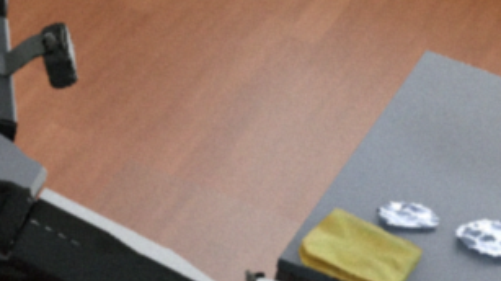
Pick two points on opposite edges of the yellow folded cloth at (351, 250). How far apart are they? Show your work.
True span ≈ 14.8 cm
Edges: (310, 231), (407, 276)
Span in the image = √((407 − 310)² + (276 − 231)²) = 107 px
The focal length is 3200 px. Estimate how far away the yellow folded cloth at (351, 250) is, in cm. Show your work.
Depth = focal length × true span / span in the image = 3200 × 14.8 / 107 = 442.6 cm
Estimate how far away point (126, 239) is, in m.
3.459
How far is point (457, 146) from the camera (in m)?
4.724
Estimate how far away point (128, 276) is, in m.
3.437
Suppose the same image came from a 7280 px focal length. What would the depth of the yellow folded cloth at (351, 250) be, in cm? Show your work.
Depth = focal length × true span / span in the image = 7280 × 14.8 / 107 = 1007.0 cm
